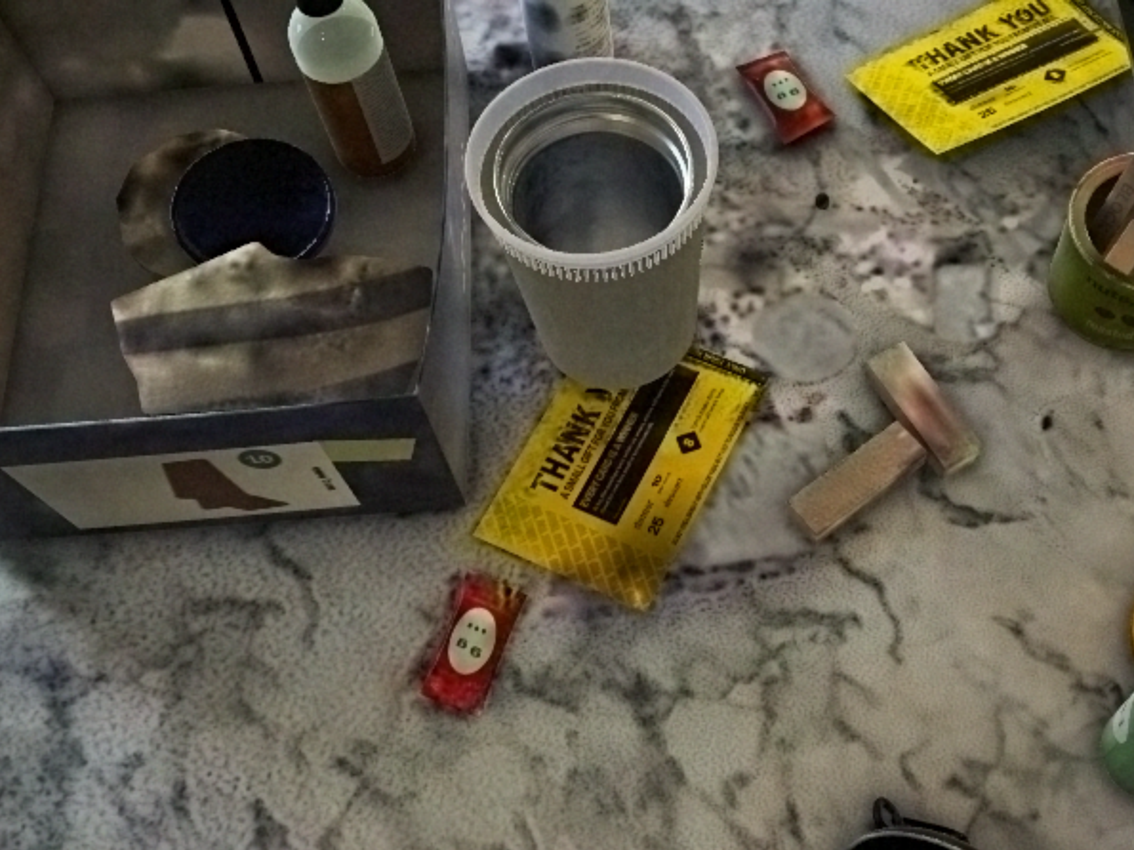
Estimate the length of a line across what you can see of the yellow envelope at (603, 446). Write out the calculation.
True size ≈ 10.2 cm
Opposite edges: (544, 415), (704, 499)
Size in pixels = √((704 - 544)² + (499 - 415)²) = 181 px
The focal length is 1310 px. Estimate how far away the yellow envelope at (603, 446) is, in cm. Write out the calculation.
Distance from the camera = focal length × true size / size in pixels = 1310 × 10.2 / 181 = 73.8 cm
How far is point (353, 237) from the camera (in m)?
0.77
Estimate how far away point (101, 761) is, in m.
0.65
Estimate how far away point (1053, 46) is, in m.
0.79
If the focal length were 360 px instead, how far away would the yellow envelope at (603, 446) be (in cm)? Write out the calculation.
Distance from the camera = focal length × true size / size in pixels = 360 × 10.2 / 181 = 20.3 cm
